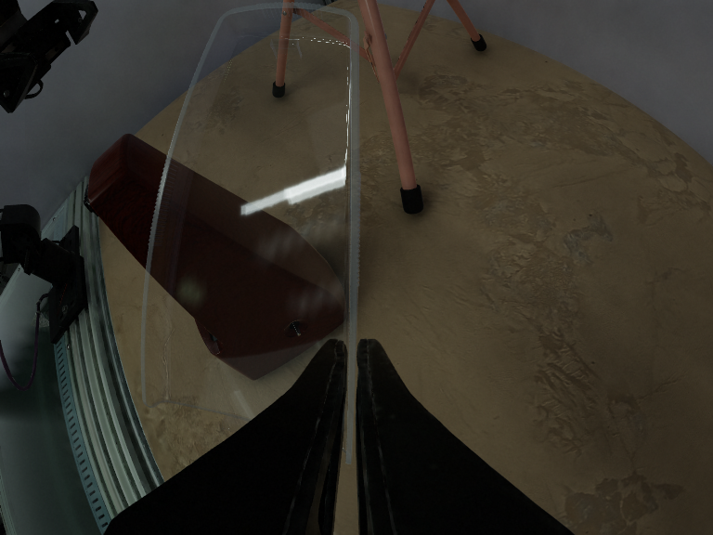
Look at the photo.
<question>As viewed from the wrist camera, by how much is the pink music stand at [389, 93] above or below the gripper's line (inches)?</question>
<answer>3.0 up</answer>
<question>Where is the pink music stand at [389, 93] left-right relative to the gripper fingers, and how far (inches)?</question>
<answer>0.9 right</answer>
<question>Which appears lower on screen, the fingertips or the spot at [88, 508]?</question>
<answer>the spot at [88, 508]</answer>
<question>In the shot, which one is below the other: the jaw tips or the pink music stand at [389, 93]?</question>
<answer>the jaw tips</answer>
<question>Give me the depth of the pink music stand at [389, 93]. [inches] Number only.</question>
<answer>9.0</answer>
